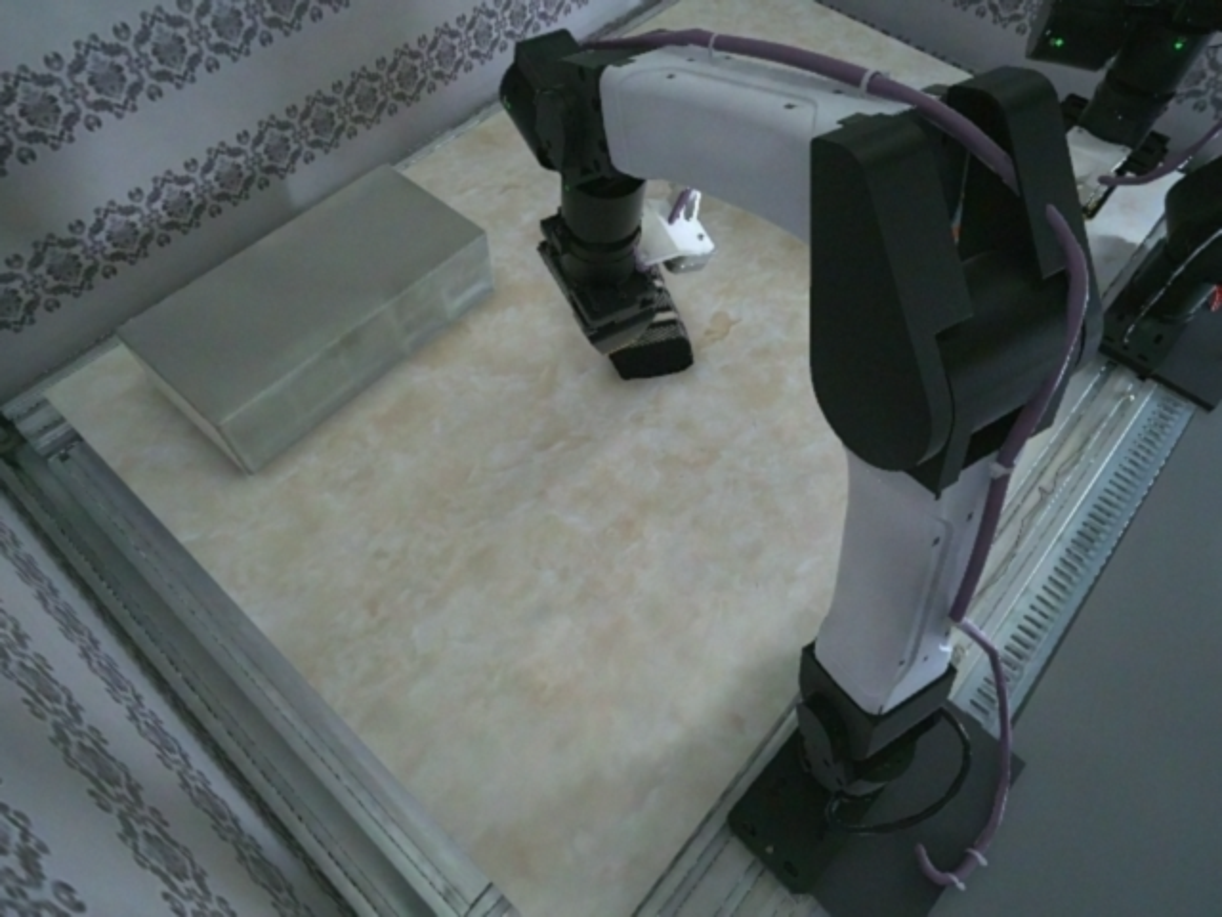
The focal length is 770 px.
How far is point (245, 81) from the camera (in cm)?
75.5
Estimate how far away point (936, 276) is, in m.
0.26
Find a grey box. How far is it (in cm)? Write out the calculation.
Pixel: (346, 268)
Endpoints: (177, 408), (444, 204)
Size in the image = √((444 - 177)² + (408 - 204)²) = 336 px
Actual size ≈ 31.1 cm
Depth = focal length · actual size / size in the image = 770 · 31.1 / 336 = 71.3 cm
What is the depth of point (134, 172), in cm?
72.5
